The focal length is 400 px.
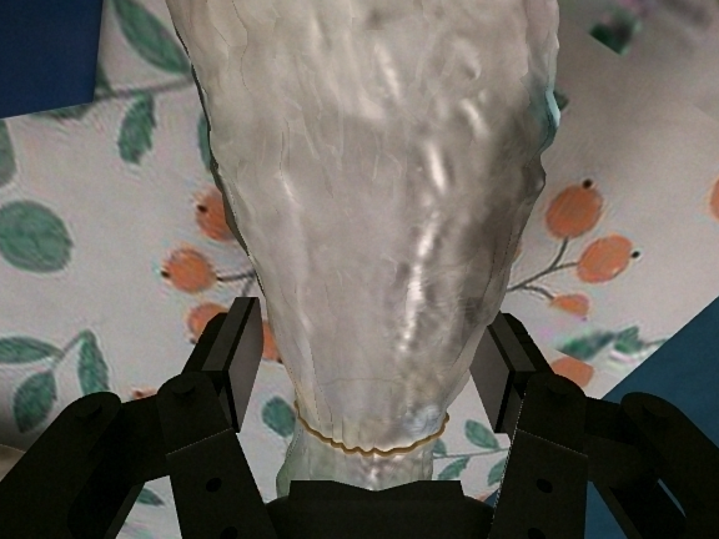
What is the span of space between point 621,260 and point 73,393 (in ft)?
0.83

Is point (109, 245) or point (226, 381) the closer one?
point (226, 381)

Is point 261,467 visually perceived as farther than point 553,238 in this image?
Yes

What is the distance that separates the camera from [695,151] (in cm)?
14.5

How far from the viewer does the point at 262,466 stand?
0.22 metres

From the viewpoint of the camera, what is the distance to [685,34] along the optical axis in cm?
12.8

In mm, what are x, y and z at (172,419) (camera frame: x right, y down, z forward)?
(-39, 31, 82)

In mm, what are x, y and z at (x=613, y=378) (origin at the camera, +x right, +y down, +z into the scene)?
(121, 52, 195)

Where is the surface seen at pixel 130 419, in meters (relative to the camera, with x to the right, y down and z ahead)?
(-0.051, 0.034, 0.088)

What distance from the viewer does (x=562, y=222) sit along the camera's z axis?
15.6 cm

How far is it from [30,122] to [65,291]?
0.07 m

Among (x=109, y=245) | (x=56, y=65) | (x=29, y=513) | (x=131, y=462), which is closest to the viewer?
(x=29, y=513)

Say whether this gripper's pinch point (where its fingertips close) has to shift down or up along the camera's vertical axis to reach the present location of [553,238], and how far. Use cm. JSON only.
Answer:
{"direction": "up", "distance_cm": 2.9}

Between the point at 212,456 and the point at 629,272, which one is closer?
the point at 212,456

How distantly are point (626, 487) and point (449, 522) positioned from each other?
1.99 inches

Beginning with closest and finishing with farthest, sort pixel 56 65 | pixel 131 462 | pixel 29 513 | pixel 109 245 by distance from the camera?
pixel 29 513, pixel 131 462, pixel 56 65, pixel 109 245

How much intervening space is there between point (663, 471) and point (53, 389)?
0.771 ft

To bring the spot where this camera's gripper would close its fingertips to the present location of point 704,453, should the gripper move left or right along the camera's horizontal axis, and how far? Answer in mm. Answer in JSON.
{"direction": "right", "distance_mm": 64}

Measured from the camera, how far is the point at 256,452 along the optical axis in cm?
21.4

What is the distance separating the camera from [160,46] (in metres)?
0.12

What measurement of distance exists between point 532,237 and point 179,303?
0.15m

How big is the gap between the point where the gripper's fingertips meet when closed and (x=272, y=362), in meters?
0.07

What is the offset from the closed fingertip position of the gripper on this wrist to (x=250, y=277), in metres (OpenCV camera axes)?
(-0.046, -0.014, 0.028)

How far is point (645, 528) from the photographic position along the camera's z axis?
84 mm

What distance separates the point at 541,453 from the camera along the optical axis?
71 millimetres

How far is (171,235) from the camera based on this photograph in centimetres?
15.4

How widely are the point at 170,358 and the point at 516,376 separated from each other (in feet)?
0.50
